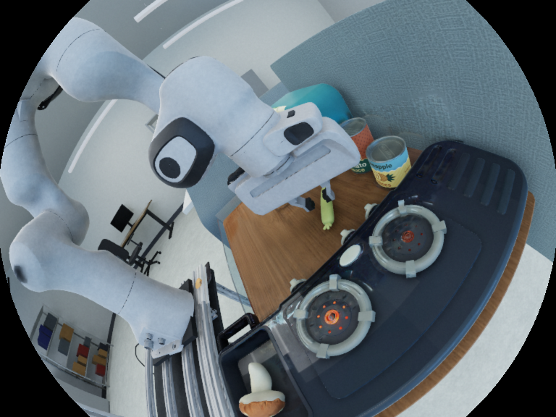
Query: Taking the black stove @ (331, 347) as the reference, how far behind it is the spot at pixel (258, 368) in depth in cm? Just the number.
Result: 3.8
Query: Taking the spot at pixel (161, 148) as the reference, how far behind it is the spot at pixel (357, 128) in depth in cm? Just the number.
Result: 10.4
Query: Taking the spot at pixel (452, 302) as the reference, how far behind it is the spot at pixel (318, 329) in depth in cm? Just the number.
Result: 6.1
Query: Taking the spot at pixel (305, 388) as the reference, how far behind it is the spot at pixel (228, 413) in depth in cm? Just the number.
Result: 4.6
